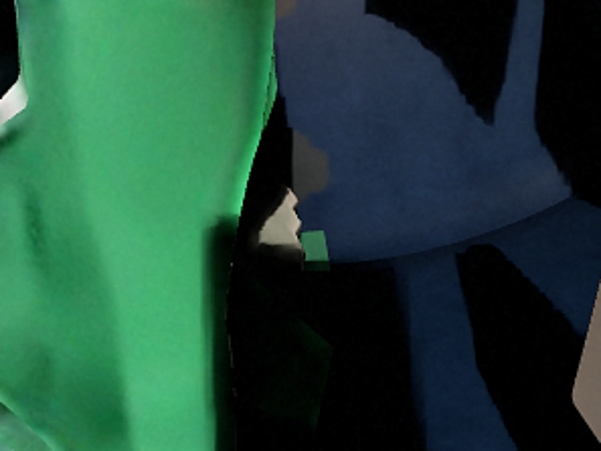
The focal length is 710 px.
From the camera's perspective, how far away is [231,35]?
7.9cm

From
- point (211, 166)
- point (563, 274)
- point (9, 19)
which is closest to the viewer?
point (211, 166)

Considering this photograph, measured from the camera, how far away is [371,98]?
0.483ft

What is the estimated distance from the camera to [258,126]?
3.17 inches

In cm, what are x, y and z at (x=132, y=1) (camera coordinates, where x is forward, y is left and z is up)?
(8.1, 2.0, 2.6)

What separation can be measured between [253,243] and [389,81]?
5.9 centimetres

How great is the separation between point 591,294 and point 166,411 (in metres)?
0.075

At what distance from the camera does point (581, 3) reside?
139 mm

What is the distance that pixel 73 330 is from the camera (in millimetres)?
90

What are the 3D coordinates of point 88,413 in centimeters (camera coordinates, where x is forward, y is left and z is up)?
(9.1, 2.7, -2.4)

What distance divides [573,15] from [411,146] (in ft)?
0.131

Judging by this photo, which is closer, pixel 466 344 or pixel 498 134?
pixel 466 344

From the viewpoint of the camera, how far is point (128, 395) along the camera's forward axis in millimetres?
91

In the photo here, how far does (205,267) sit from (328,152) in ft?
0.234

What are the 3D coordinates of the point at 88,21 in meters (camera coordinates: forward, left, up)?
(0.082, 0.025, 0.024)

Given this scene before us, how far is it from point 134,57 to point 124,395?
42mm

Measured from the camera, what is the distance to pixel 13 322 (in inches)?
3.53

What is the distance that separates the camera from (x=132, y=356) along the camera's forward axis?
89mm

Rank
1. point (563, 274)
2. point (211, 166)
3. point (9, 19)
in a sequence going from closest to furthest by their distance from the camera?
1. point (211, 166)
2. point (9, 19)
3. point (563, 274)

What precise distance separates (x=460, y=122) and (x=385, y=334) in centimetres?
4.9

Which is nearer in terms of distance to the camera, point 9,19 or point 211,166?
point 211,166

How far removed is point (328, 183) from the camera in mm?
153
